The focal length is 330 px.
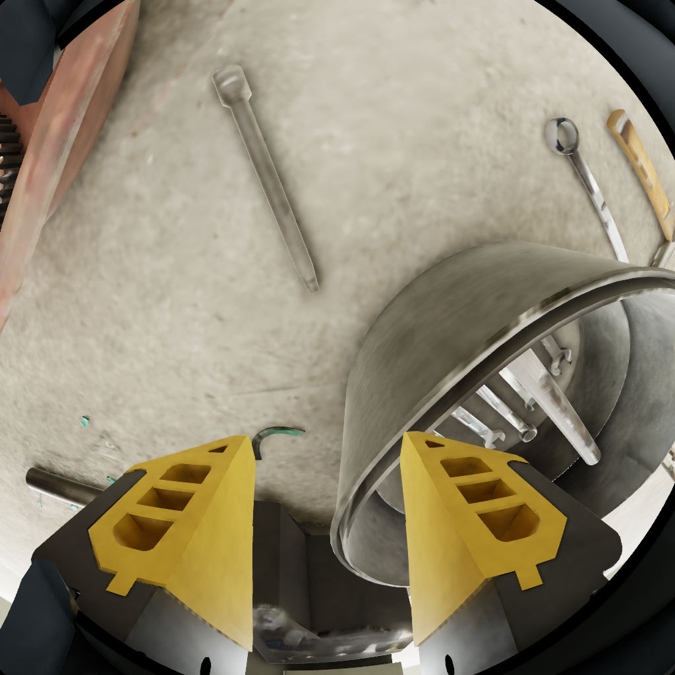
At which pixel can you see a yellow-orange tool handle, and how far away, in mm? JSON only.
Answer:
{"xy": [649, 181], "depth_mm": 206}

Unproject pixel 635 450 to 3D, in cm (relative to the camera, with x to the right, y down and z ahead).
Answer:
(32.3, 12.3, 23.4)

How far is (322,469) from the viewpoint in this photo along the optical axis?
0.35m

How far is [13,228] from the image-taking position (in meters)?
0.09

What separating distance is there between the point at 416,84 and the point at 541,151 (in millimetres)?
123

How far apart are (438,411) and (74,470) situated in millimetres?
489

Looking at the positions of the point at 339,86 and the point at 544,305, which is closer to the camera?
the point at 544,305

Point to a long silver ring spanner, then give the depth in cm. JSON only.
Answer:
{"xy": [575, 160], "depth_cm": 20.5}

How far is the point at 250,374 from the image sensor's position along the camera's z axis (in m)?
0.28

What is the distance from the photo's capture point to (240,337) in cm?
26.5

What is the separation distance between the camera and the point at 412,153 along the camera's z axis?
0.690 feet

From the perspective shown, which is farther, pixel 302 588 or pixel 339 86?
pixel 302 588

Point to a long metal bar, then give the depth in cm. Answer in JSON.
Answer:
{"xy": [525, 363], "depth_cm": 19.0}

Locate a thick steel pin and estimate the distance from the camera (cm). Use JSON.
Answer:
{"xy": [34, 478], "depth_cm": 30.3}

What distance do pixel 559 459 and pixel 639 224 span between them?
0.976 ft

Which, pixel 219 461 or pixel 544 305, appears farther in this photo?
pixel 544 305

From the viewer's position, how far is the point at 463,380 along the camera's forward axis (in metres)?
0.12

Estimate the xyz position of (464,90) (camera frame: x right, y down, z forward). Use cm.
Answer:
(9.7, -18.9, 18.7)

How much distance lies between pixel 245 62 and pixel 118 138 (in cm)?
11.0

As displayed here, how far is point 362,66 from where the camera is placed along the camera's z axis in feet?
0.58

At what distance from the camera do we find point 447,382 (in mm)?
121

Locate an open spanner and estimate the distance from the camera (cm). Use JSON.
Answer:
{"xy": [482, 432], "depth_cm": 33.0}

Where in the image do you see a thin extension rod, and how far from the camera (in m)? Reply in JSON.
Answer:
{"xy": [224, 80], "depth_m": 0.156}
